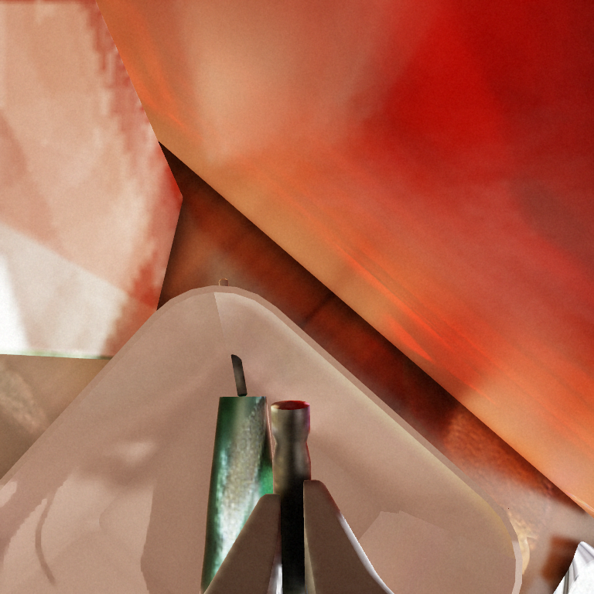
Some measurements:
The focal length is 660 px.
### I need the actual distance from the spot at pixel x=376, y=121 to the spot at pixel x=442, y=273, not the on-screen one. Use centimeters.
Roughly 3.9 cm.

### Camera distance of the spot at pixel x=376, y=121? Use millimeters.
Roughly 83 mm.

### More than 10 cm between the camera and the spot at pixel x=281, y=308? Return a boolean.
True

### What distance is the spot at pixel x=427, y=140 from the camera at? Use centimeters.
Roughly 7.7 cm.

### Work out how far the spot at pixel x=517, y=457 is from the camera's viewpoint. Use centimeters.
Roughly 20.6 cm.

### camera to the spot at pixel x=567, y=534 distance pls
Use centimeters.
Roughly 20.5 cm.

